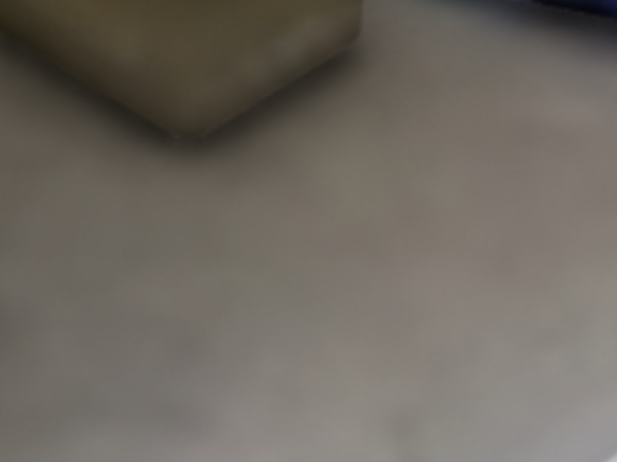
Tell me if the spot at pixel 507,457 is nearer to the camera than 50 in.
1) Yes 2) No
1
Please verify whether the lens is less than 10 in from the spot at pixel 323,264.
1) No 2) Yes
1
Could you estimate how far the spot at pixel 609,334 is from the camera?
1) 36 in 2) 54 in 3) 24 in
3
